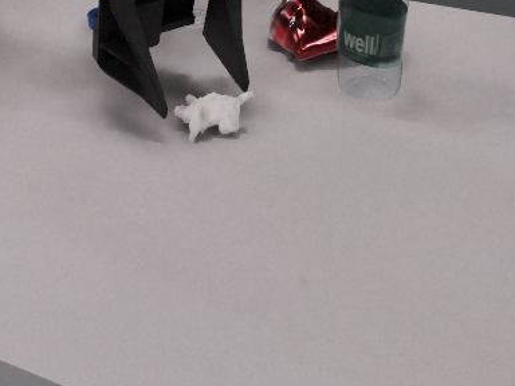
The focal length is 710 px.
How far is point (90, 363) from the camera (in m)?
0.38
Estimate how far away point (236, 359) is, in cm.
37.9
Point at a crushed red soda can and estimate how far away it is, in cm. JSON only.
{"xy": [306, 19], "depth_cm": 67.2}
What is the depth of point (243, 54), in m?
0.58
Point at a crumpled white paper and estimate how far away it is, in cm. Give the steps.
Position in the image: (209, 113)
Edges: (211, 93), (221, 133)
Apparent size = √((221 - 211)² + (133 - 93)²) = 41 px
Physical size ≈ 3.3 cm
Distance from the camera = focal length · physical size / apparent size = 710 · 3.3 / 41 = 57.1 cm
